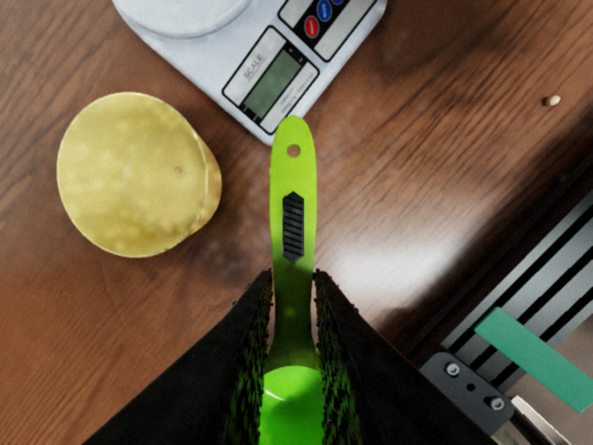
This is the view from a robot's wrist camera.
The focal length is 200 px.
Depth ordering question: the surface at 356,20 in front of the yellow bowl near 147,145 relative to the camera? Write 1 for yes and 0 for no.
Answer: 1
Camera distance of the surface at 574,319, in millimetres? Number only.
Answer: 142
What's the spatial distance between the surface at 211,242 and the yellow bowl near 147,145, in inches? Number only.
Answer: 4.3
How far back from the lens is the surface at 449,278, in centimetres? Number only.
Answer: 18.0
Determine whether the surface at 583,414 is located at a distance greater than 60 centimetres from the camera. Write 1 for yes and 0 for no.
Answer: 1
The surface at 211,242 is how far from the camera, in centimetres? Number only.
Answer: 19.7
